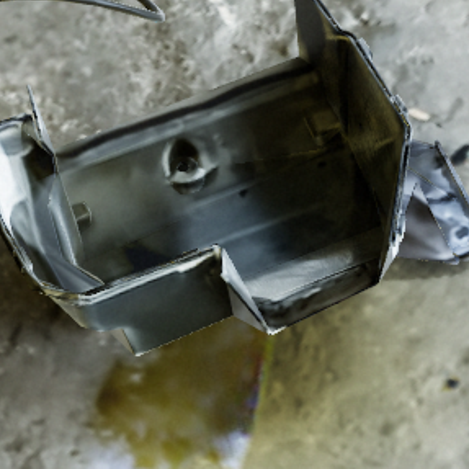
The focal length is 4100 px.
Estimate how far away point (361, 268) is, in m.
2.72
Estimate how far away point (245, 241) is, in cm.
283.0
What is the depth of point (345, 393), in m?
2.76
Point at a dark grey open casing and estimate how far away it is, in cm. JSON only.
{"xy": [334, 134], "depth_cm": 285.9}
